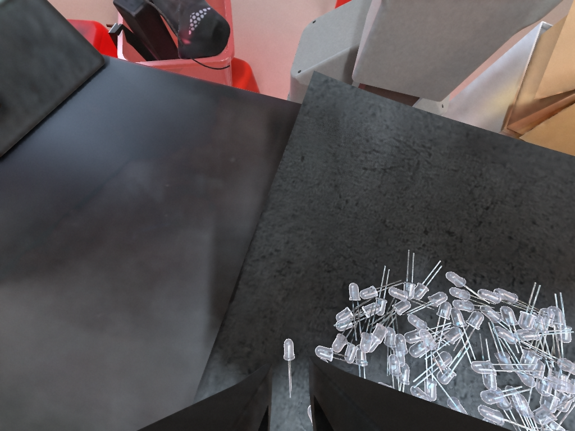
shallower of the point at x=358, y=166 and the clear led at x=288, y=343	the clear led at x=288, y=343
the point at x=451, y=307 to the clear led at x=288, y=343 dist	0.092 metres
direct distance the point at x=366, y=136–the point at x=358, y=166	0.020 metres
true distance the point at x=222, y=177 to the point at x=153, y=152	0.050 metres
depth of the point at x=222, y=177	0.127 metres
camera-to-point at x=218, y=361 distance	0.098 metres
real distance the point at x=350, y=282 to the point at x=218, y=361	0.081 metres
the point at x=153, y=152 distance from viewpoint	0.129 metres
